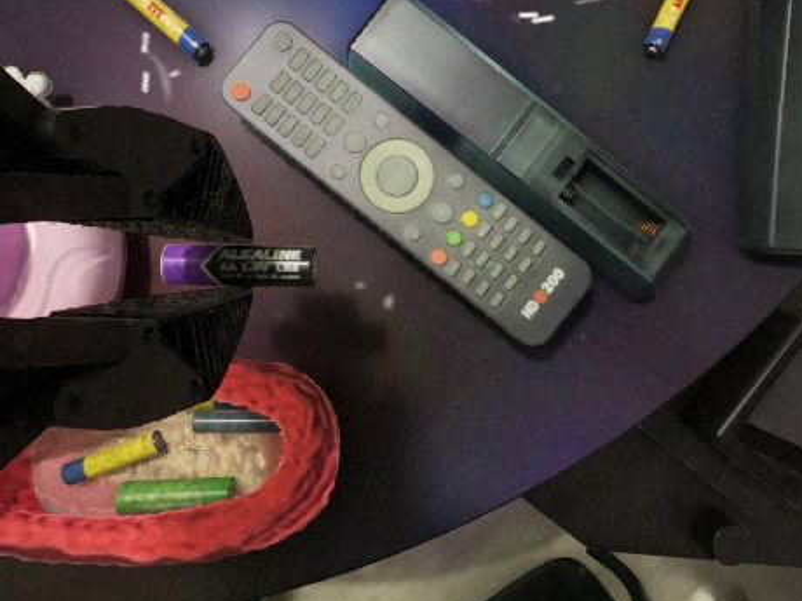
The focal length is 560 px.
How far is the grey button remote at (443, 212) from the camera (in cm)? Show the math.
True size: about 18.8 cm
Endpoints: (244, 52), (568, 313)
Size in the image = sqrt((568 - 244)^2 + (313 - 52)^2) = 416 px
Depth = focal length * true size / size in the image = 560 * 18.8 / 416 = 25.3 cm
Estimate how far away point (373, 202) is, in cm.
25.2
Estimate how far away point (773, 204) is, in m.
0.27
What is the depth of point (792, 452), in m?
0.54
